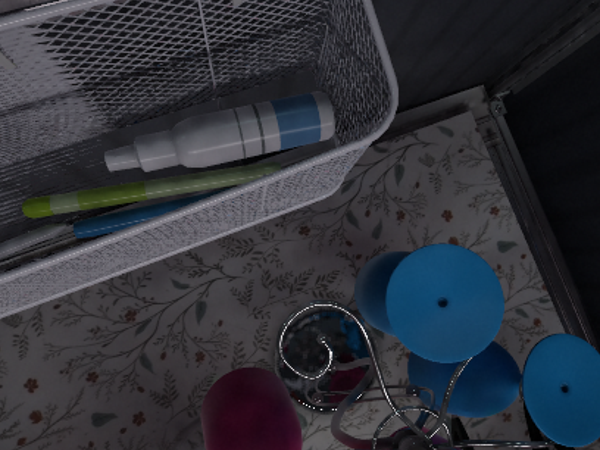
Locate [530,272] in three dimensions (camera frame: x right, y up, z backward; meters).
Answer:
(0.342, -0.071, -0.659)

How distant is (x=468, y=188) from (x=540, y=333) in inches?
9.28

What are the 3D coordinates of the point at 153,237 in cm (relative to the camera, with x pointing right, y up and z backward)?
(-6.5, -0.6, -19.7)

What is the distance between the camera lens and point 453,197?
2.164 ft

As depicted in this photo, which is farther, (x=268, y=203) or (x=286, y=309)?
(x=286, y=309)

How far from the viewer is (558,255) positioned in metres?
0.709

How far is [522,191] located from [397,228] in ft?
0.789

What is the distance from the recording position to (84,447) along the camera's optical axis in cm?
56.2

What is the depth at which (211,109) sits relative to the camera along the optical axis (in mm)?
430

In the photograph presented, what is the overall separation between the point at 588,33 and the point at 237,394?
0.577 m

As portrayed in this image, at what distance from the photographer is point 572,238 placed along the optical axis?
68.8 centimetres

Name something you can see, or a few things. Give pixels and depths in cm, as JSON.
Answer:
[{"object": "white mesh basket", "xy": [134, 238], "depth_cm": 18.4}, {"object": "glue bottle", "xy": [311, 119], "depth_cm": 24.6}, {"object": "blue wine glass", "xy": [425, 309], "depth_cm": 28.6}, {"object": "green marker", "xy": [81, 203], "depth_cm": 24.2}, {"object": "metal wine glass rack", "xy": [338, 380], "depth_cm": 58.8}]

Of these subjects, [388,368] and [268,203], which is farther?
[388,368]

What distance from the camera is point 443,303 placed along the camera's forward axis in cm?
29.0

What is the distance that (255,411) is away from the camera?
13.23 inches

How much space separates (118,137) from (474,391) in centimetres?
39.2

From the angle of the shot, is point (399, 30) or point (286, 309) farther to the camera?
point (286, 309)

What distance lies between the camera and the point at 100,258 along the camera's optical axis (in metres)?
0.197
